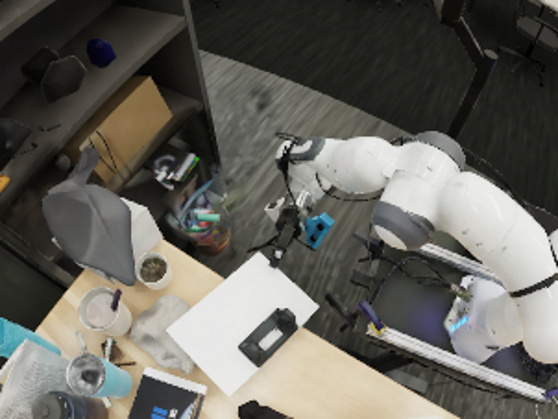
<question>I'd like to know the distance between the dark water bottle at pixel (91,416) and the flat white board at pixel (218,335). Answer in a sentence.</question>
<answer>That's roughly 13.1 in.</answer>
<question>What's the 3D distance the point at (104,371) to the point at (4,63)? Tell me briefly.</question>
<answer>~44.3 in</answer>
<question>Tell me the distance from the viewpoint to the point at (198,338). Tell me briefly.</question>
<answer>Looks like 29.3 in.</answer>
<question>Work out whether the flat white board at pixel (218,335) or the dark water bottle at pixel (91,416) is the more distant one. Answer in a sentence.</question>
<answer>It would be the flat white board.</answer>
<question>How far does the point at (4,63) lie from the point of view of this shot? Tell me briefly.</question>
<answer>Approximately 38.0 in.</answer>
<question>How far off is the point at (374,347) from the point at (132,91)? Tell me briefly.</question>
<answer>About 63.8 in.</answer>
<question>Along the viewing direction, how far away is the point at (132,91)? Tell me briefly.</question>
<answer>About 47.0 in.</answer>
